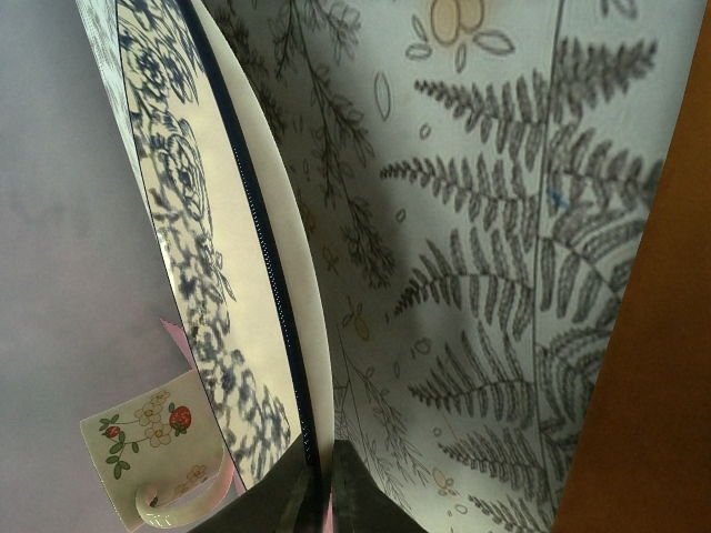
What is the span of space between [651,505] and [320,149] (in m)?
0.117

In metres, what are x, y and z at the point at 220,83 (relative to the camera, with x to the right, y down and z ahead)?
(-0.027, -0.036, 0.103)

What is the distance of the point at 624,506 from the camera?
4.03 inches

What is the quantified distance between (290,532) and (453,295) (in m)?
0.067

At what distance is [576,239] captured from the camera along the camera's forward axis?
9.2 centimetres

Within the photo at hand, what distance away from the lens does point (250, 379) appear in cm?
24.9

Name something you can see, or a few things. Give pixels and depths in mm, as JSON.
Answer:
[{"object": "cream mug", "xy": [183, 436], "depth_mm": 433}, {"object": "cream plate", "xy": [226, 181], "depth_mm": 193}]

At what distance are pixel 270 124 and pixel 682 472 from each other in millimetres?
146

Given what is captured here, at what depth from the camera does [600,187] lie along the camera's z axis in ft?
0.276

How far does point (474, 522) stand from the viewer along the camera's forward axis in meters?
0.165

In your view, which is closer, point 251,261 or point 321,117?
point 321,117

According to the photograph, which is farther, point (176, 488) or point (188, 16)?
point (176, 488)

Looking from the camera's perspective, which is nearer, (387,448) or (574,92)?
(574,92)

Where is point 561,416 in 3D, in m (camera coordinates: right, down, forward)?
(0.045, 0.033, 0.113)

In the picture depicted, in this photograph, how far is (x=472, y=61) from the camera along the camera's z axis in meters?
0.095

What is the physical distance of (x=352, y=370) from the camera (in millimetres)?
199

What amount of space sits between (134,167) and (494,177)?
357 mm

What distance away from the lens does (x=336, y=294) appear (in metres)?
0.184
